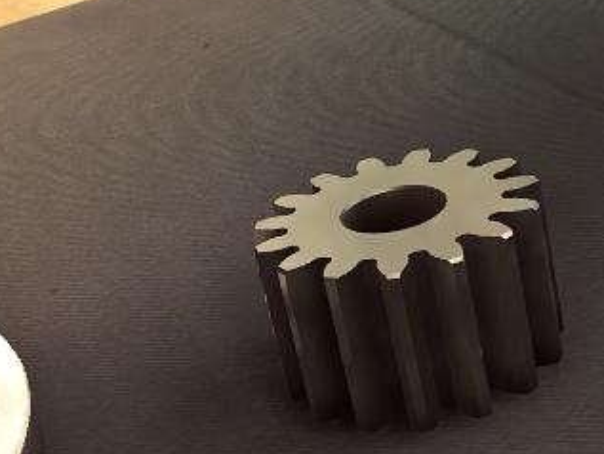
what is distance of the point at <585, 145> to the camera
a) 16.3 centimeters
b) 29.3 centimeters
b)

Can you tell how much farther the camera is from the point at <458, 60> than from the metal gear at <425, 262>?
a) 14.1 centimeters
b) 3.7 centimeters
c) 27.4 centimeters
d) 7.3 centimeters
a)

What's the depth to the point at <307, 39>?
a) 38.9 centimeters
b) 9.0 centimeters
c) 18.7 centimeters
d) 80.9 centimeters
a)

